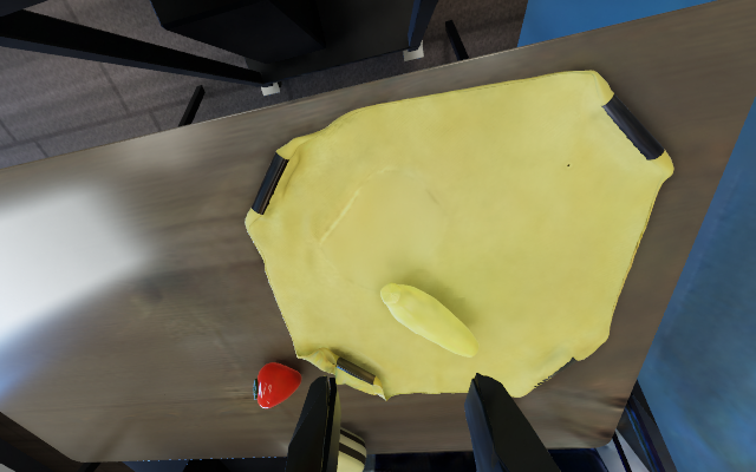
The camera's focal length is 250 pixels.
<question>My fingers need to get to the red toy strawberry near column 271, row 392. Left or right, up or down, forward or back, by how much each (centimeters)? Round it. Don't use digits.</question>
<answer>Left twelve centimetres, down fourteen centimetres, forward eight centimetres.</answer>
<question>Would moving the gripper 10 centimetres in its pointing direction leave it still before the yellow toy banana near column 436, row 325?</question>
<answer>No.</answer>
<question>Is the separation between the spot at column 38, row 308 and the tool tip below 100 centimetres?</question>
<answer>Yes.</answer>
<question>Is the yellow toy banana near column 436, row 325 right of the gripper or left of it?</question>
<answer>Right.</answer>
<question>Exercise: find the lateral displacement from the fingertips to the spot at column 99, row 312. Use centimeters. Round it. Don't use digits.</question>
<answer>Left thirty centimetres.</answer>
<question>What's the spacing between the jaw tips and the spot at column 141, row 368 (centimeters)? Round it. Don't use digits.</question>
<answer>Thirty-six centimetres.</answer>
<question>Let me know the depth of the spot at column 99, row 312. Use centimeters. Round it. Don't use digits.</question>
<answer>Twenty-six centimetres.</answer>
